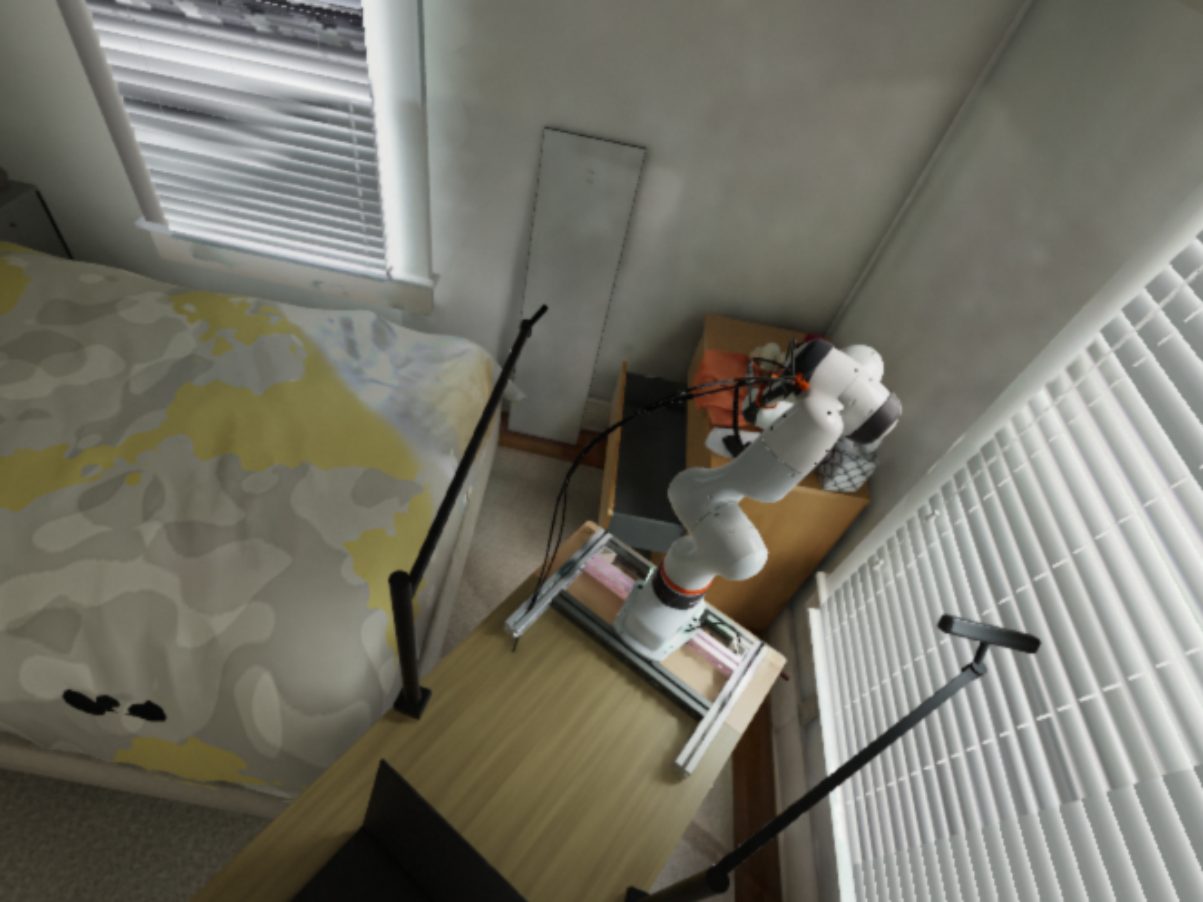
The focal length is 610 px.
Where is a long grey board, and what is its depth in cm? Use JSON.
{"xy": [565, 258], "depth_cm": 225.1}
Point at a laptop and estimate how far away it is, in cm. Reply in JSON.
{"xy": [409, 897], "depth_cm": 107.1}
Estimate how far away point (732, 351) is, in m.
2.172
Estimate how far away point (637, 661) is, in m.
1.388
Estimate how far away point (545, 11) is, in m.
1.744
